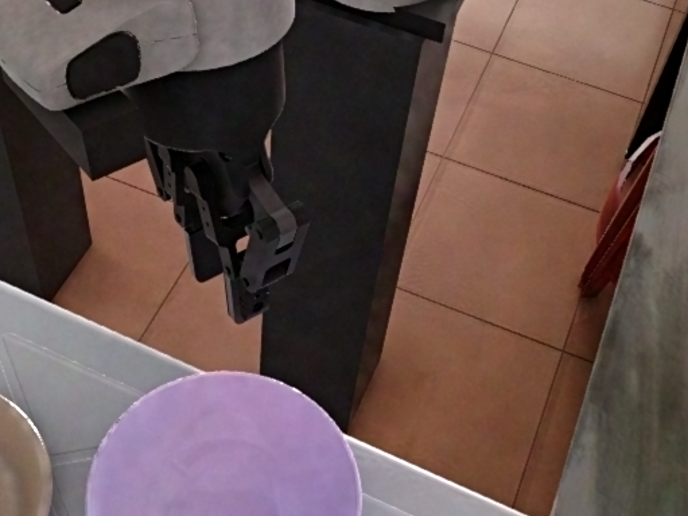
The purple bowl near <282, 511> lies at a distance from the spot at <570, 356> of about 107.4 centimetres.
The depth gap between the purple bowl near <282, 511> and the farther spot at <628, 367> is 10.0 centimetres.
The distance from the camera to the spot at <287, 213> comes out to 47.5 centimetres.
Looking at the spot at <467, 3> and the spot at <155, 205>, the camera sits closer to the spot at <155, 205>.
